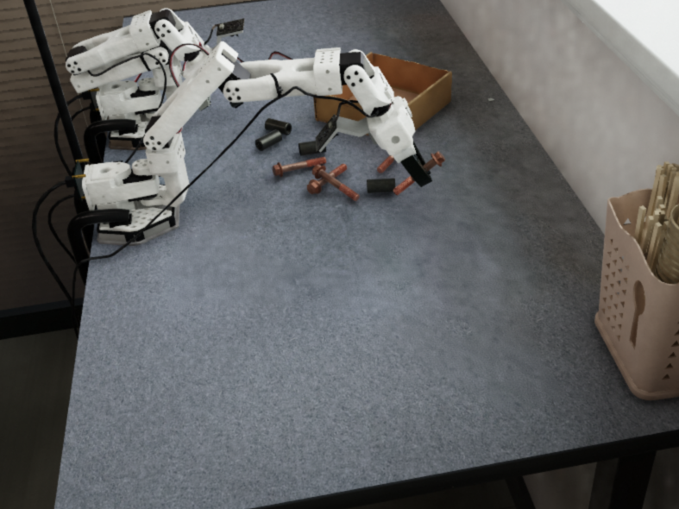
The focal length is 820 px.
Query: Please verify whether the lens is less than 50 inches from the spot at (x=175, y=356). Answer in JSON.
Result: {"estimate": true}
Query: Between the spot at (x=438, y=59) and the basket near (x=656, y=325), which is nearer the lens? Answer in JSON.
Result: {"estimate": "basket near (x=656, y=325)"}
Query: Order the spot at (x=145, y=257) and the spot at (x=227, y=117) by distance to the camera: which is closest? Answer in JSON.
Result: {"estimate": "spot at (x=145, y=257)"}
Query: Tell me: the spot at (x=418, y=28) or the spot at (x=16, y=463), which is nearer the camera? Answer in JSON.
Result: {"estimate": "spot at (x=418, y=28)"}
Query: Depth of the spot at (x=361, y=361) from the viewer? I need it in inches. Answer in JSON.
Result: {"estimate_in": 32.2}
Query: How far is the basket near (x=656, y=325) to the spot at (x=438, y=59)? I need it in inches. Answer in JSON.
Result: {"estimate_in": 30.4}
